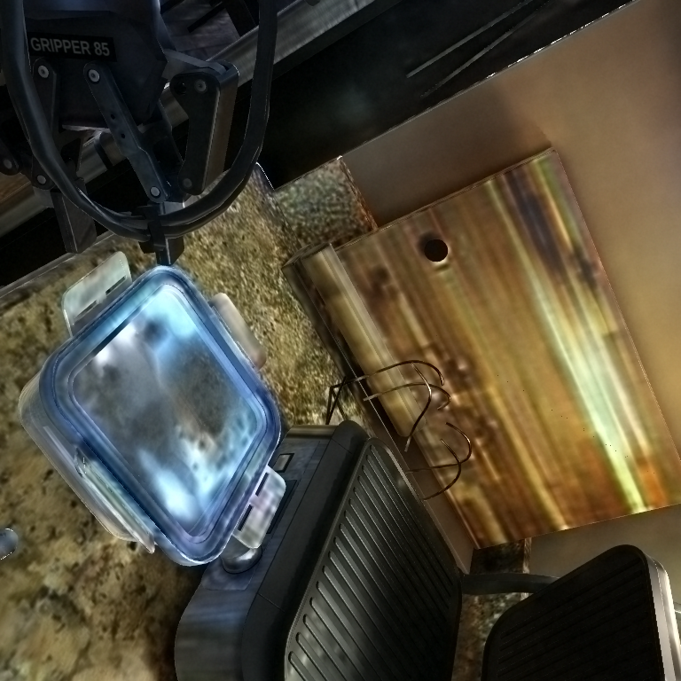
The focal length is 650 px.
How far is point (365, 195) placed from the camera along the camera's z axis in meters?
0.795

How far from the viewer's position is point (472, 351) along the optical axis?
807 millimetres

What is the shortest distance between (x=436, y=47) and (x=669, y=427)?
21.47 inches

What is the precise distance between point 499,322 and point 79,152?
0.558 m

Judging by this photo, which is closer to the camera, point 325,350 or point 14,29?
point 14,29

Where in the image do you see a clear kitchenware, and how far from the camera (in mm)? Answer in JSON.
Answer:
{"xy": [205, 437], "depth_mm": 471}

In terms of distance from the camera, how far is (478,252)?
2.460 ft

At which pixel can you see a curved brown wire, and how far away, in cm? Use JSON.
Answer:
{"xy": [426, 383], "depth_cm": 70.5}

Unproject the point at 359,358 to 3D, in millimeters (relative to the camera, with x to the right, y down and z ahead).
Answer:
(24, 23, 800)

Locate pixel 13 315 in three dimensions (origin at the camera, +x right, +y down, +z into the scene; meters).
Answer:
(-0.225, -0.017, 0.445)

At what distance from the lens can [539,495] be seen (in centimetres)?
87.9

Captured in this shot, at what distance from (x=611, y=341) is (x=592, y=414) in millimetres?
103

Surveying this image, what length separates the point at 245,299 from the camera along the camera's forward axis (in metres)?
0.687

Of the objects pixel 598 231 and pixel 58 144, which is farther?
pixel 598 231

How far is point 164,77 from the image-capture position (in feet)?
0.952

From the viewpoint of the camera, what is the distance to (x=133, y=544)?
47.0 centimetres

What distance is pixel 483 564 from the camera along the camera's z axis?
91.6 cm

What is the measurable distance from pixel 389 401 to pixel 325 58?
1.368 ft

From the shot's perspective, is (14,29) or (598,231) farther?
(598,231)
